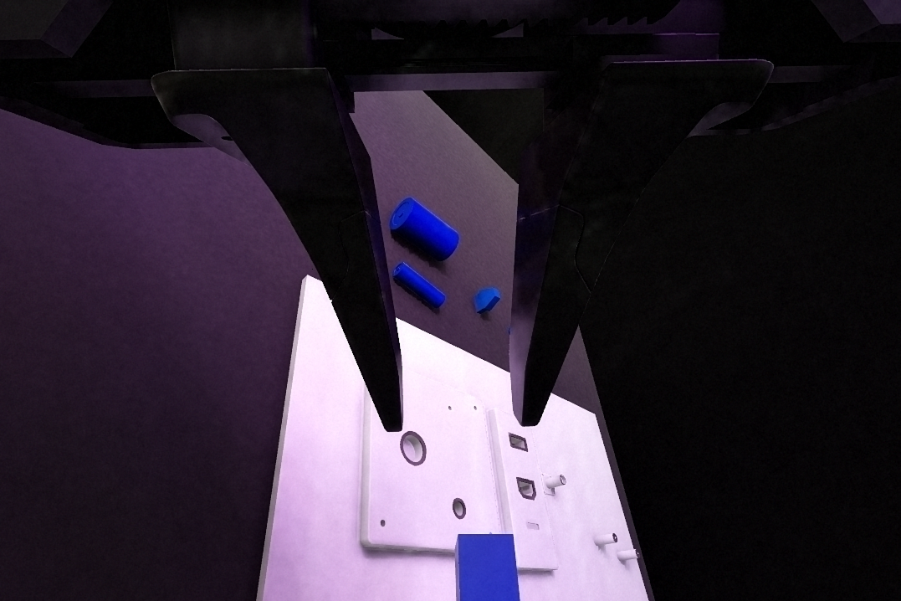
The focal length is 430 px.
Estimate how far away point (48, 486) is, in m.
0.15
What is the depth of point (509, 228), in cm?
60.3
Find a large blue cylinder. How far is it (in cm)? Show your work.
Location: (403, 218)
Endpoints: (395, 209), (453, 252)
Size in pixels = √((453 − 395)² + (252 − 209)²) = 72 px
True size ≈ 6.5 cm
Distance from the camera = focal length × true size / size in pixels = 430 × 6.5 / 72 = 38.8 cm
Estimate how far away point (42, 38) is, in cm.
6.2
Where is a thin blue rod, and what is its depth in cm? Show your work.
Location: (425, 292)
Endpoints: (395, 267), (442, 303)
Size in pixels = √((442 − 395)² + (303 − 267)²) = 59 px
True size ≈ 5.1 cm
Distance from the camera = focal length × true size / size in pixels = 430 × 5.1 / 59 = 37.2 cm
